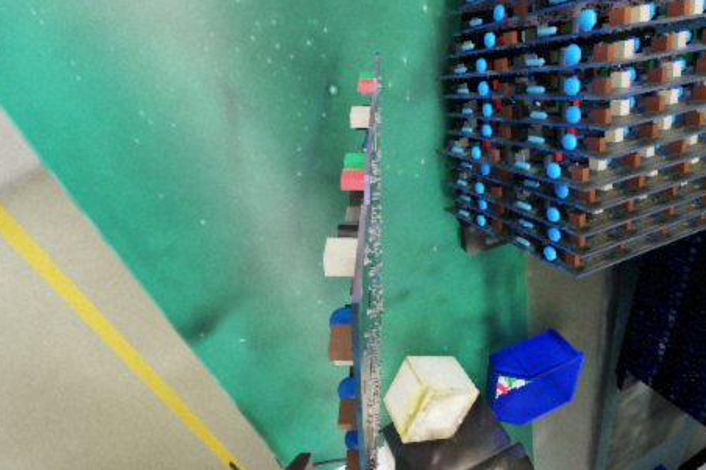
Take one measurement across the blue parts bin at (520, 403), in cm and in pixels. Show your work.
Physical span ≈ 12.1 cm
Edge pixels: (518, 342), (550, 412)
Span in the image = sqrt((550 - 518)^2 + (412 - 342)^2) = 77 px
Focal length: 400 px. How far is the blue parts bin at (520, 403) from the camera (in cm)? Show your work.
Distance = focal length * physical span / span in the image = 400 * 12.1 / 77 = 62.9 cm
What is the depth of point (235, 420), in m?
1.44
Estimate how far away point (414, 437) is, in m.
0.49
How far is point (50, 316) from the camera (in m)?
1.02
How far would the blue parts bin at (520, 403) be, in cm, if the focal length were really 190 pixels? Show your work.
Distance = focal length * physical span / span in the image = 190 * 12.1 / 77 = 29.9 cm
